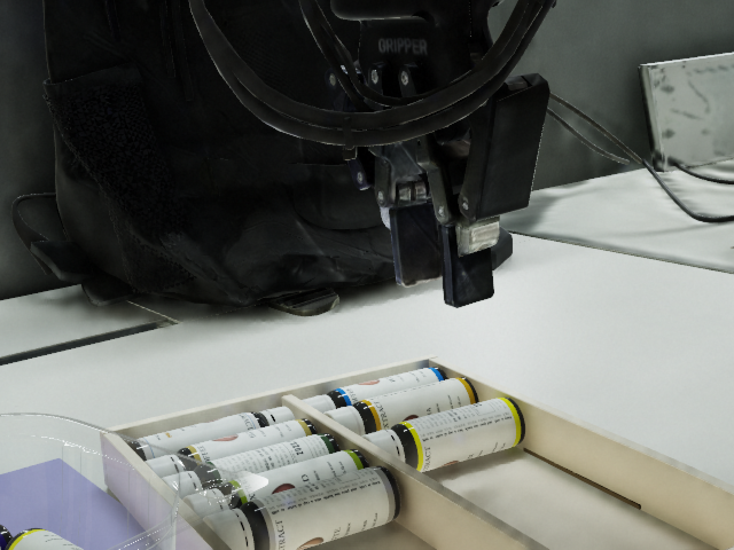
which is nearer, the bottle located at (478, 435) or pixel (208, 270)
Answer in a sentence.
Between the bottle located at (478, 435) and pixel (208, 270), the one that comes first in depth is the bottle located at (478, 435).

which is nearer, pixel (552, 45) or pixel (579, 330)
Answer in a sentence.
Between pixel (552, 45) and pixel (579, 330), the one that comes first in depth is pixel (579, 330).

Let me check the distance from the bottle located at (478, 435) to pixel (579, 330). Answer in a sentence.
The direct distance between the bottle located at (478, 435) and pixel (579, 330) works out to 22.3 cm.

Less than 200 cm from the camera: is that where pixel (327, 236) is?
Yes

